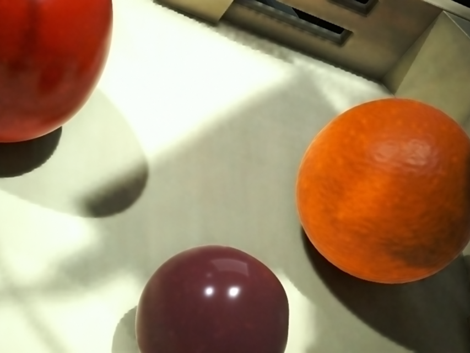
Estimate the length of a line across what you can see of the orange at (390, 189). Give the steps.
Real span ≈ 6.9 cm
Edges: (390, 98), (390, 283)
Apparent span = 283 − 98 = 185 px
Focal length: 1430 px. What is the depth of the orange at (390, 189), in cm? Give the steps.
Depth = focal length × real span ÷ apparent span = 1430 × 6.9 ÷ 185 = 53.3 cm
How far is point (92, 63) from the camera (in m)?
0.476
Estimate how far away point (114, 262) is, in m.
0.496
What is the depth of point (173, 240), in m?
0.518
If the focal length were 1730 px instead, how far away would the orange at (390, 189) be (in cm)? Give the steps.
Depth = focal length × real span ÷ apparent span = 1730 × 6.9 ÷ 185 = 64.5 cm
